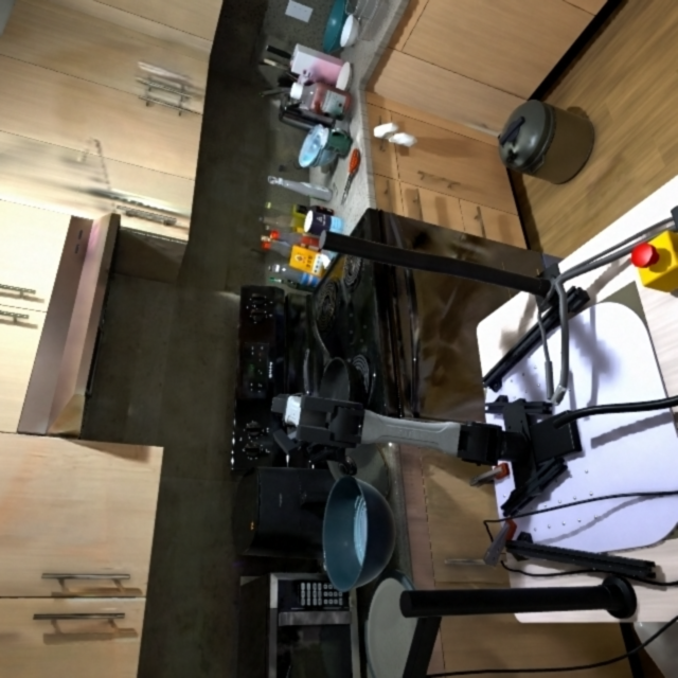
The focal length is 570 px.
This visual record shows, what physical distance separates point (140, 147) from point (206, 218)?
42.5 cm

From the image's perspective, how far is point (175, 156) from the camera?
7.239 ft

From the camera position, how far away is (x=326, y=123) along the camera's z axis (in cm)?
259.6

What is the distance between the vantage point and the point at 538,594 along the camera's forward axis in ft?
2.822

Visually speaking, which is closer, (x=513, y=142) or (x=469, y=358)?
(x=469, y=358)

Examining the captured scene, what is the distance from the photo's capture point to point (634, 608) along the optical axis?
0.904 meters

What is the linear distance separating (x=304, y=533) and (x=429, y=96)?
1889 millimetres

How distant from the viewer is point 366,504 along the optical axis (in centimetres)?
141.8

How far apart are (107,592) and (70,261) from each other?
1014mm

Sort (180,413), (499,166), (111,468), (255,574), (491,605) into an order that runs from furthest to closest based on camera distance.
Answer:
(499,166)
(180,413)
(255,574)
(111,468)
(491,605)

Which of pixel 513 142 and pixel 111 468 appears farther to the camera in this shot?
pixel 513 142

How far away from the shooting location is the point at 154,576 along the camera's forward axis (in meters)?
1.764

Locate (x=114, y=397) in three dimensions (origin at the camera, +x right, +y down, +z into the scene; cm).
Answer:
(-78.1, 20.5, 197.3)

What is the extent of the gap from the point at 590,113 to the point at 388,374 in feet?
4.967

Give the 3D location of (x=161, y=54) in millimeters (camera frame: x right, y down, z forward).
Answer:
(-767, -1229, 2448)

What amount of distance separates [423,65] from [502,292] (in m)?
1.074

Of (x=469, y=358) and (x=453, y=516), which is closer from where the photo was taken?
(x=453, y=516)

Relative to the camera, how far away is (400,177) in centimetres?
225.5

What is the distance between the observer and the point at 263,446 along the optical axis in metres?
1.954

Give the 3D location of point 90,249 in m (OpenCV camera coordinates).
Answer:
(-0.805, -0.290, 1.836)

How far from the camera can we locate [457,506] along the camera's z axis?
163.1cm

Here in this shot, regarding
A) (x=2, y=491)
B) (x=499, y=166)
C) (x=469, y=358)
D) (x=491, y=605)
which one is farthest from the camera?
(x=499, y=166)

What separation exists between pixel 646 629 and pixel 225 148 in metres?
2.478
